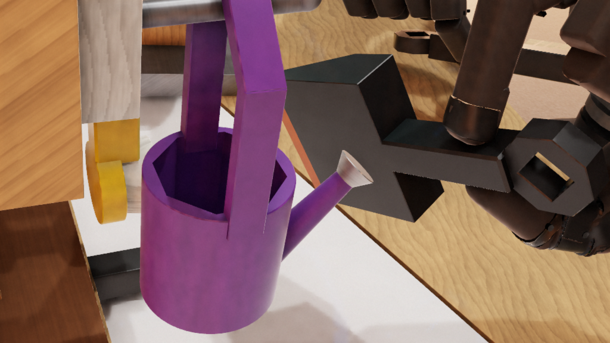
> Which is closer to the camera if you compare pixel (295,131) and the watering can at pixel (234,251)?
the watering can at pixel (234,251)
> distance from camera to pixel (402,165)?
24.6 cm
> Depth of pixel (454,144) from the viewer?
22.5 cm
